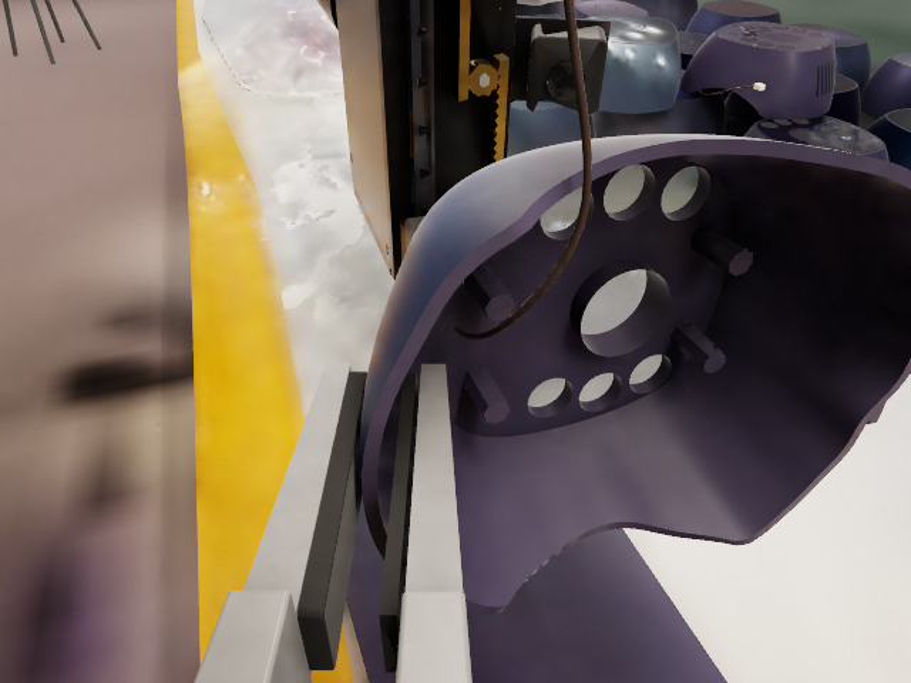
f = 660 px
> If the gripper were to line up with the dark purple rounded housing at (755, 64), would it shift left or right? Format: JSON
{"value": "right"}
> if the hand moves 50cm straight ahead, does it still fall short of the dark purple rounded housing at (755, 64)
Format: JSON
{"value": false}
